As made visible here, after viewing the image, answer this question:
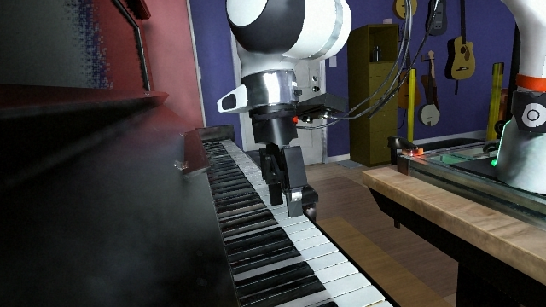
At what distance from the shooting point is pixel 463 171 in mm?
526

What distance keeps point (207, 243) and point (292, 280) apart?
0.129 metres

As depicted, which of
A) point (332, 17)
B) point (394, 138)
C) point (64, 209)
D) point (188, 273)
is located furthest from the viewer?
point (394, 138)

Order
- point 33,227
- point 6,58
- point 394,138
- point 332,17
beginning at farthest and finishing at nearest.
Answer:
point 394,138 → point 332,17 → point 6,58 → point 33,227

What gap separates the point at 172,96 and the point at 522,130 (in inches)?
53.18

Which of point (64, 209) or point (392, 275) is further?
point (392, 275)

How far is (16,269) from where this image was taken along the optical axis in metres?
0.113

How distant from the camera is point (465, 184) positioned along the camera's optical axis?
0.500m

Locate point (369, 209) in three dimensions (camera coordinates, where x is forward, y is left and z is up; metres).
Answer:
(2.186, -0.739, -0.427)

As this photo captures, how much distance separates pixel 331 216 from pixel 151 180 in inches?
76.93

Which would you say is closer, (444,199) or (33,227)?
(33,227)

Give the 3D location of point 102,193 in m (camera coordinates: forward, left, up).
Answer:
(0.212, 0.126, -0.029)

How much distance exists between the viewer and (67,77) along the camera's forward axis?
36.3 centimetres

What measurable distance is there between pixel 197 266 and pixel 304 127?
447 millimetres

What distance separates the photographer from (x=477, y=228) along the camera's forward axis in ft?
1.360

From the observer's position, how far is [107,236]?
170 mm

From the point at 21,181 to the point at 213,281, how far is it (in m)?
0.134

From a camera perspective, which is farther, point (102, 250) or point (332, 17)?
point (332, 17)

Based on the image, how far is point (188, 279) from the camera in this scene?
0.188m

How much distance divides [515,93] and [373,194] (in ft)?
1.141

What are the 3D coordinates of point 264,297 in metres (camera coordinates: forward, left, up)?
(0.297, 0.009, -0.149)

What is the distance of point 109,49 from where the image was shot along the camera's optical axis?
0.600 m

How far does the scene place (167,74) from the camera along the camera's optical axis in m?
1.400
